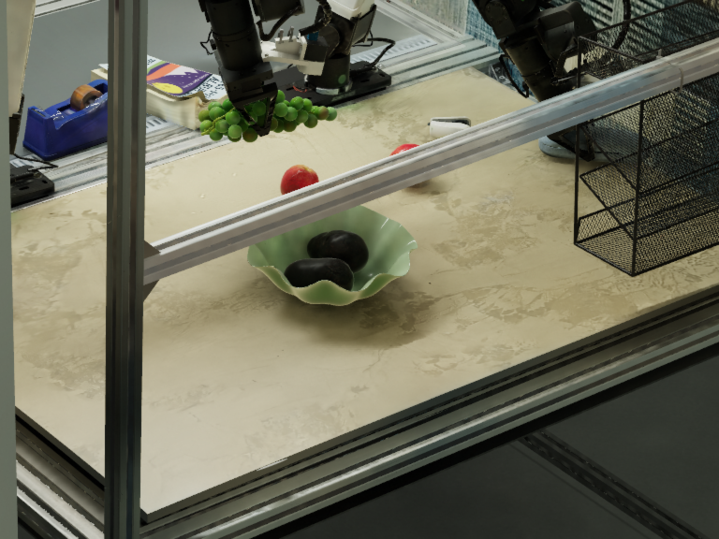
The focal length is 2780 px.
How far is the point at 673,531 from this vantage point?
4.282 metres

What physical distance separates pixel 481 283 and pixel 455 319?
10.5cm

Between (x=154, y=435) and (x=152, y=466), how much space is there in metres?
0.067

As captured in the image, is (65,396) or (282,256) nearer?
(65,396)

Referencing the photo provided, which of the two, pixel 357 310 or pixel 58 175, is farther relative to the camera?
pixel 58 175

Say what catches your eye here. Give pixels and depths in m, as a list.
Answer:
- black mesh organizer (636, 219): 3.527 m

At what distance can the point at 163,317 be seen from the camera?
358.4cm

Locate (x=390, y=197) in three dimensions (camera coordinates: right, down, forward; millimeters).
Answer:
(44, -100, 3896)

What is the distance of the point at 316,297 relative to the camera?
3.589 m

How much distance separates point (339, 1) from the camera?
405.4 centimetres

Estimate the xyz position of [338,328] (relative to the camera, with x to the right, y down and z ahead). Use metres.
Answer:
(-0.027, 0.077, 3.577)

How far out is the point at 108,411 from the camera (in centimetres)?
306.7

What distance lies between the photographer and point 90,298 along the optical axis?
3618 millimetres

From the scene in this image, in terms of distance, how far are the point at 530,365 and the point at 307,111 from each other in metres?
0.522

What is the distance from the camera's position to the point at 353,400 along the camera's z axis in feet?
11.246

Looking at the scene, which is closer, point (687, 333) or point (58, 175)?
point (687, 333)

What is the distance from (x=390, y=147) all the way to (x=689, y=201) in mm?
596

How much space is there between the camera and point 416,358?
3.521m
